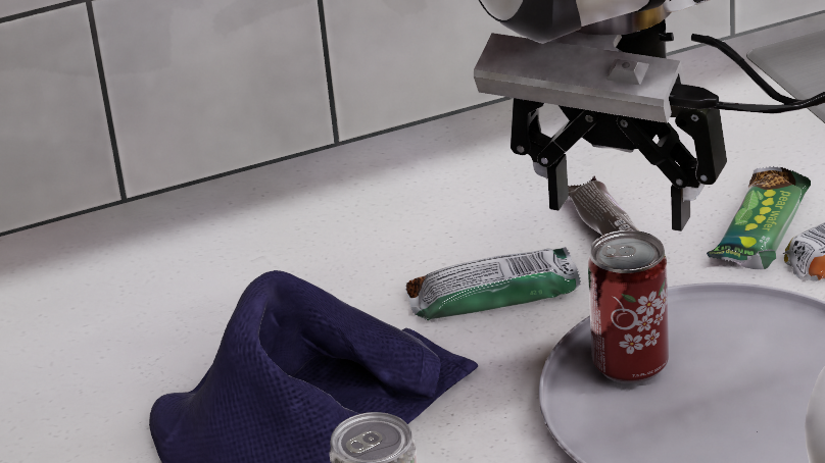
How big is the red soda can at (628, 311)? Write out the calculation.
Physical size ≈ 11.3 cm
Edges: (626, 230), (630, 383)
Size in the image = √((630 − 626)² + (383 − 230)²) = 153 px
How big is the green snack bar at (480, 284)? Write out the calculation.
Physical size ≈ 13.7 cm
Edges: (408, 298), (576, 267)
Size in the image = √((576 − 408)² + (298 − 267)²) = 171 px
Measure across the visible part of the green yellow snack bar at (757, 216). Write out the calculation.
Physical size ≈ 4.2 cm
Edges: (740, 207), (786, 233)
Size in the image = √((786 − 740)² + (233 − 207)²) = 53 px
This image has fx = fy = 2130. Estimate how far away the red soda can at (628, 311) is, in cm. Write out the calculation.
Distance from the camera = focal length × physical size ÷ size in the image = 2130 × 11.3 ÷ 153 = 157.3 cm
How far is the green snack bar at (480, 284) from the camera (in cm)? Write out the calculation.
Distance from the camera = focal length × physical size ÷ size in the image = 2130 × 13.7 ÷ 171 = 170.6 cm
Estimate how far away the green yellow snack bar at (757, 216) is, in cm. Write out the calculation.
Distance from the camera = focal length × physical size ÷ size in the image = 2130 × 4.2 ÷ 53 = 168.8 cm
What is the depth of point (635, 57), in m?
1.367
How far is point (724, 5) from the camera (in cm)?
201.3
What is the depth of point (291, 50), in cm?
187.7
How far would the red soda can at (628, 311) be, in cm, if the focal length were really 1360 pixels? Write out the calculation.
Distance from the camera = focal length × physical size ÷ size in the image = 1360 × 11.3 ÷ 153 = 100.4 cm
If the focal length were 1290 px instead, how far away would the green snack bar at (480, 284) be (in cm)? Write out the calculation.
Distance from the camera = focal length × physical size ÷ size in the image = 1290 × 13.7 ÷ 171 = 103.4 cm
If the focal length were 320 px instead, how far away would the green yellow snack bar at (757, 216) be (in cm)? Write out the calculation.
Distance from the camera = focal length × physical size ÷ size in the image = 320 × 4.2 ÷ 53 = 25.4 cm
